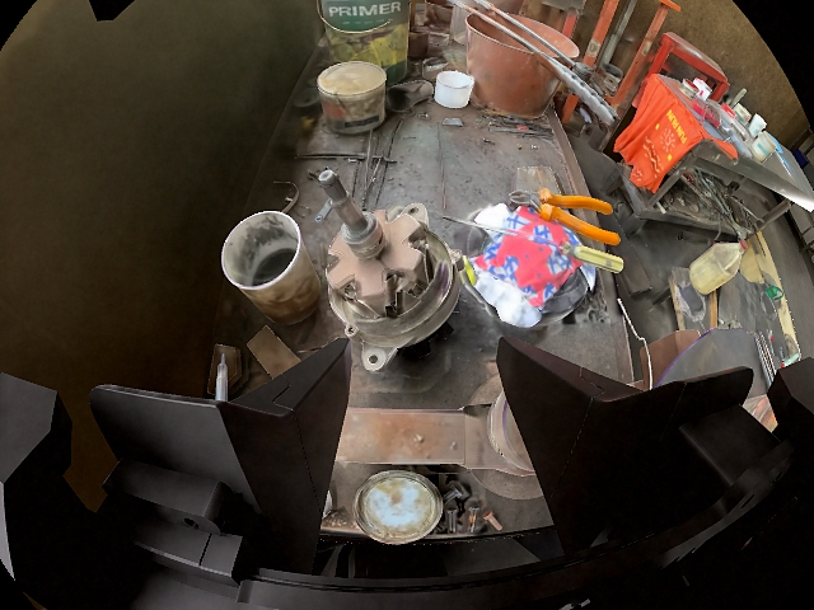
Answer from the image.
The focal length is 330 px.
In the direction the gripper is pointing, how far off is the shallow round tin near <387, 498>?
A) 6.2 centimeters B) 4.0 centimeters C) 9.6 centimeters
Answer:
C
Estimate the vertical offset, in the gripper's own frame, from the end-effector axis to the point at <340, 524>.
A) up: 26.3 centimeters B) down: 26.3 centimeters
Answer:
B
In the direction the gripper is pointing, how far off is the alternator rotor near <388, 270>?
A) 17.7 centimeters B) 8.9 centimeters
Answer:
A
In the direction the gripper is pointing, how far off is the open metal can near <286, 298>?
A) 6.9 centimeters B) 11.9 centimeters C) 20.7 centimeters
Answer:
C
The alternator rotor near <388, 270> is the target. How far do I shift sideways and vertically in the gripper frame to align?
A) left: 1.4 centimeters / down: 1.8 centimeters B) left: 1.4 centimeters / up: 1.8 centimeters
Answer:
A
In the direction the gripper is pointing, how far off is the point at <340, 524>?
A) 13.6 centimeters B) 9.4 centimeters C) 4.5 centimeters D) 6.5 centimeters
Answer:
B
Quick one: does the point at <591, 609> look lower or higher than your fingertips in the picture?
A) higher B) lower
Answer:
B
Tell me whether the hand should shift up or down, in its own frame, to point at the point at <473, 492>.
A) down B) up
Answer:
A
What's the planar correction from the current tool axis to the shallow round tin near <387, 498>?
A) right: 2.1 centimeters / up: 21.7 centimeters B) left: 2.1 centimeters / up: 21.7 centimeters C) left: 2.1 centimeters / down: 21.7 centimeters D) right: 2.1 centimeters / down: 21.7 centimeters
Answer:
C
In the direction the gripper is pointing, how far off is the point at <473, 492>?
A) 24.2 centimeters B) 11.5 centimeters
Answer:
B
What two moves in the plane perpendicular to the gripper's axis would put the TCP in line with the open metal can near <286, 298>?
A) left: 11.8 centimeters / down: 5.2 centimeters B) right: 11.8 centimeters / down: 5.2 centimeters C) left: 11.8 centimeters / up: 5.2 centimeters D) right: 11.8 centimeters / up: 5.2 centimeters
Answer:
A
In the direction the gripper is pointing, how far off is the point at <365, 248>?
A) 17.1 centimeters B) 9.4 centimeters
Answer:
A
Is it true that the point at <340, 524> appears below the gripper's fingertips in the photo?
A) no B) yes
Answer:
B
